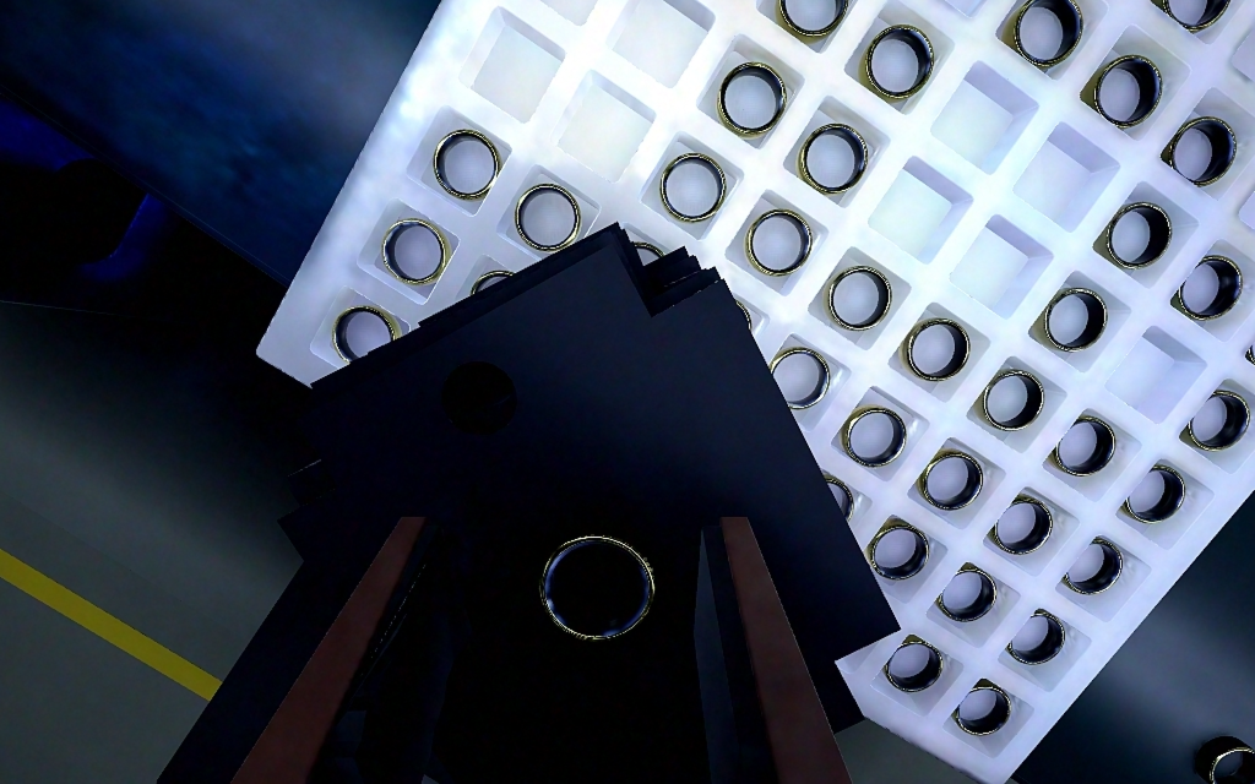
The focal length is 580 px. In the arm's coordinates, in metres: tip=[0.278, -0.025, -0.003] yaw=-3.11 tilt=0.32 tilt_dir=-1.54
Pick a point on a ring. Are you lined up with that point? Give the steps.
Ring: pixel (623, 620)
Going straight down, the gripper lands at: (584, 540)
Offset right in the picture ≈ 0.007 m
Offset up in the picture ≈ -0.018 m
Picture right, in the arm's axes = (cos(yaw), sin(yaw)) = (cos(-3.11), sin(-3.11)) = (-1.000, -0.032)
Picture up, in the arm's axes = (-sin(yaw), cos(yaw)) = (0.032, -1.000)
Move = offset right · picture right + offset up · picture up = 0.007 · (-1.000, -0.032) + (-0.018) · (0.032, -1.000) = (-0.008, 0.018) m
New position = tip + move = (0.278, -0.025) + (-0.008, 0.018) = (0.270, -0.007) m
Length of the move = √((-0.008)² + 0.018²) = 0.01970 m
Lined up (within 0.02 m)? 0.01970 < 0.02, so yes
